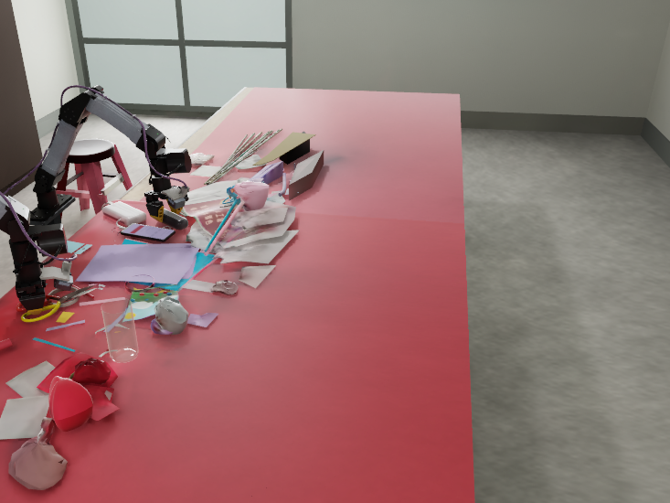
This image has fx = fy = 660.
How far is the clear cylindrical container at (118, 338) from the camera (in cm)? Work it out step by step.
True span ≈ 14.6 cm
Opposite edges: (118, 362), (120, 297)
Span in pixels = √((120 − 118)² + (362 − 297)²) = 65 px
Depth = focal length × true span ÷ span in pixels = 660 × 14.6 ÷ 65 = 148.2 cm
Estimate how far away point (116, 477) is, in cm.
117.6
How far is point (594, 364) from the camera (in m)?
2.61
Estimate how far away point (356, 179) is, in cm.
243.0
